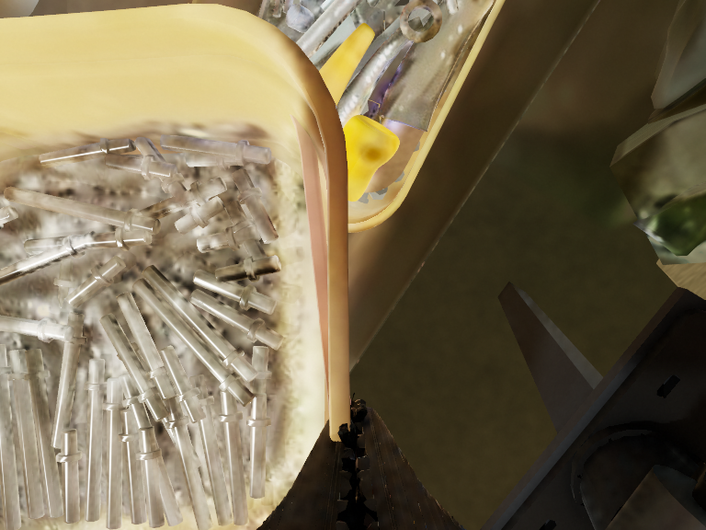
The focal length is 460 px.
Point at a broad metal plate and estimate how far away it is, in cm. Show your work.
Pixel: (411, 103)
Edges: (410, 45), (454, 67)
Size in the image = √((454 − 410)² + (67 − 45)²) = 49 px
Real size ≈ 2.6 cm
Depth = focal length × real size / size in the image = 460 × 2.6 / 49 = 24.4 cm
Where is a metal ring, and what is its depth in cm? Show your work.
Pixel: (434, 10)
Edges: (400, 21), (442, 21)
Size in the image = 442 − 400 = 42 px
Real size ≈ 2.2 cm
Depth = focal length × real size / size in the image = 460 × 2.2 / 42 = 24.1 cm
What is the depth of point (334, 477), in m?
0.065
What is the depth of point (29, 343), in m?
0.152
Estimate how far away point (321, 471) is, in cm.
6.7
